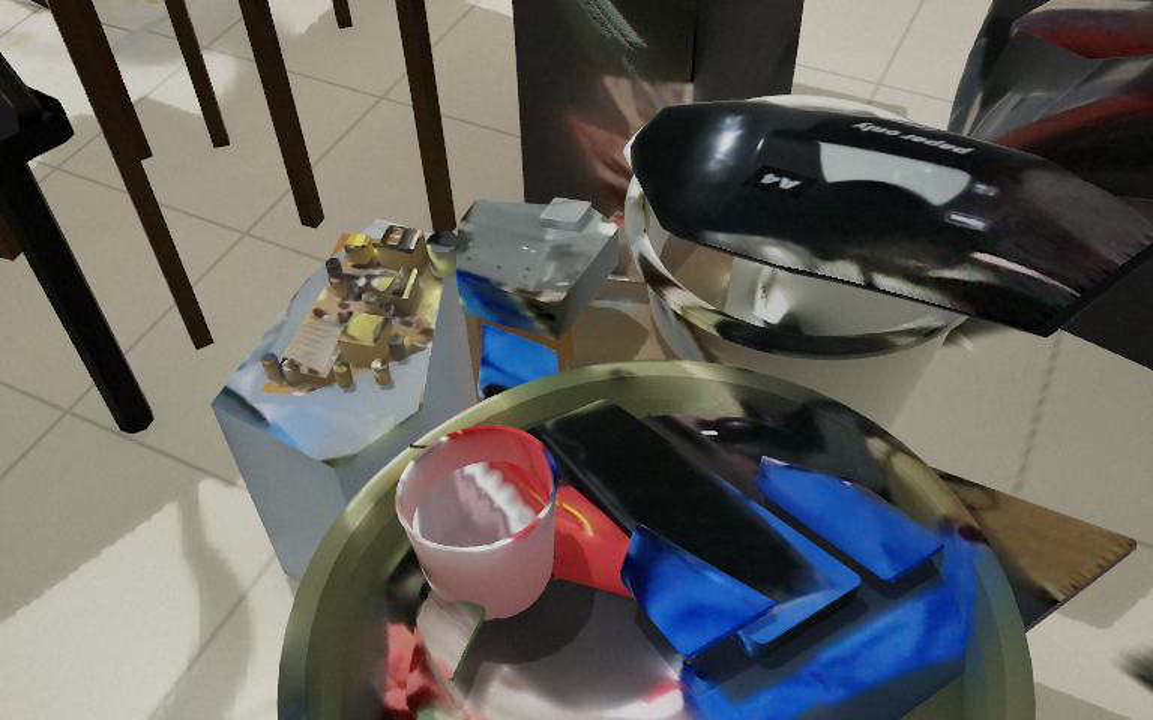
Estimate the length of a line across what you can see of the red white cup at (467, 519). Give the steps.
True size: about 9.7 cm
Endpoints: (398, 516), (555, 525)
Size in pixels = sqrt((555 - 398)^2 + (525 - 516)^2) = 157 px
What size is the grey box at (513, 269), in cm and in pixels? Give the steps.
True size: about 14.7 cm
Endpoints: (431, 269), (614, 269)
Size in pixels = 614 - 431 = 183 px
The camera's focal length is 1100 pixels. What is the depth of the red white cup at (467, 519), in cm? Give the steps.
Distance = focal length * true size / size in pixels = 1100 * 9.7 / 157 = 68.0 cm
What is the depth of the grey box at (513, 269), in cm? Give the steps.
Distance = focal length * true size / size in pixels = 1100 * 14.7 / 183 = 88.4 cm
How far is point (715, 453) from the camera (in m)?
0.799
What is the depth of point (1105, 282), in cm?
78.9
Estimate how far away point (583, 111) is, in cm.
116.2
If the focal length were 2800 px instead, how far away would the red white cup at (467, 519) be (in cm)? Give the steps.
Distance = focal length * true size / size in pixels = 2800 * 9.7 / 157 = 173.0 cm
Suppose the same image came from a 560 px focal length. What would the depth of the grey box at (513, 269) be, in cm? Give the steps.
Distance = focal length * true size / size in pixels = 560 * 14.7 / 183 = 45.0 cm
